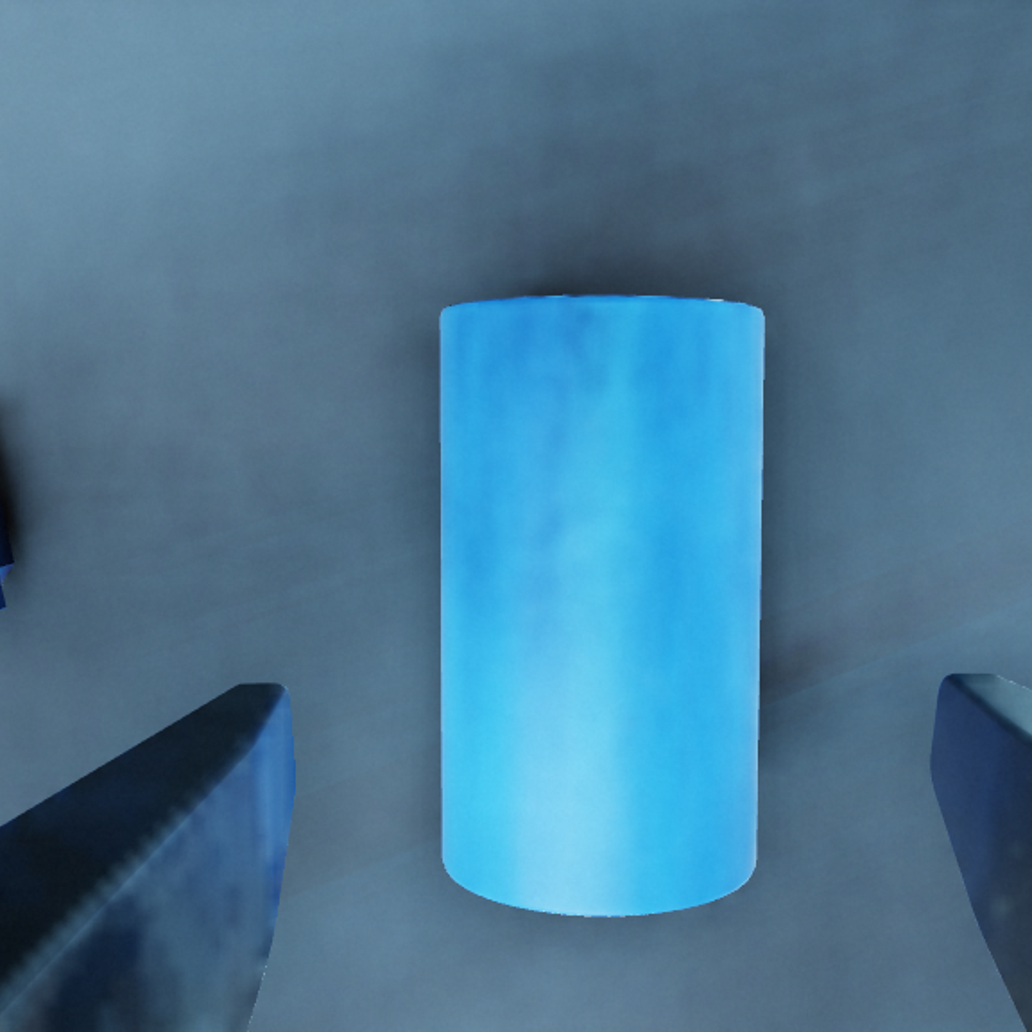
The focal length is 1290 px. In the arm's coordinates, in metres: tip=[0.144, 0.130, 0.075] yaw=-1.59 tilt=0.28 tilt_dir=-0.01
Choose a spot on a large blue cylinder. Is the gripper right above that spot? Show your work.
Large blue cylinder: at (642, 810)
Spot straight below the gripper: (608, 716)
Gap right in the picture: about 0.003 m
Gap up in the picture: about -0.009 m
Picture right, in the arm's axes = (cos(yaw), sin(yaw)) = (cos(-1.59), sin(-1.59)) = (-0.019, -1.000)
Picture up, in the arm's axes = (-sin(yaw), cos(yaw)) = (1.000, -0.019)
Move = gap right * picture right + gap up * picture up = 0.003 * (-0.019, -1.000) + (-0.009) * (1.000, -0.019) = (-0.009, -0.003) m
Target = tip + move = (0.144, 0.130) + (-0.009, -0.003) = (0.135, 0.127) m
Length of the move = sqrt((-0.009)^2 + (-0.003)^2) = 0.009 m
Lined up (within 0.02 m)? 0.009 < 0.02, so yes
